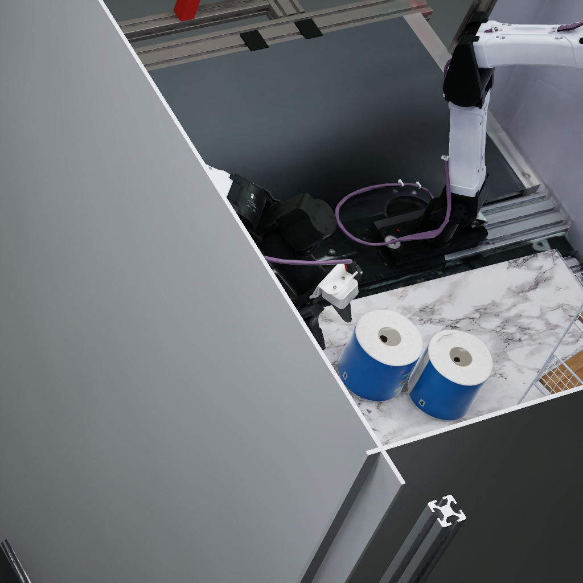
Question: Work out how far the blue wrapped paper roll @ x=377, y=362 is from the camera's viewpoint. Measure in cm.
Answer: About 322 cm

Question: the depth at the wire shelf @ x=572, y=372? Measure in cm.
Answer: About 301 cm

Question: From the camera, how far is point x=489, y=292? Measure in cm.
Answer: About 352 cm

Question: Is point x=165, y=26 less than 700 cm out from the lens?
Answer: Yes

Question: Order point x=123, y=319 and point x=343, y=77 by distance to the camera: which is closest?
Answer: Point x=123, y=319

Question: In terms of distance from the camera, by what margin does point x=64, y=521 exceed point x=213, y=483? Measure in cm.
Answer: About 41 cm

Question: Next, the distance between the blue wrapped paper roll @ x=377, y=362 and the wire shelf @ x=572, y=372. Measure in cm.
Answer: About 35 cm

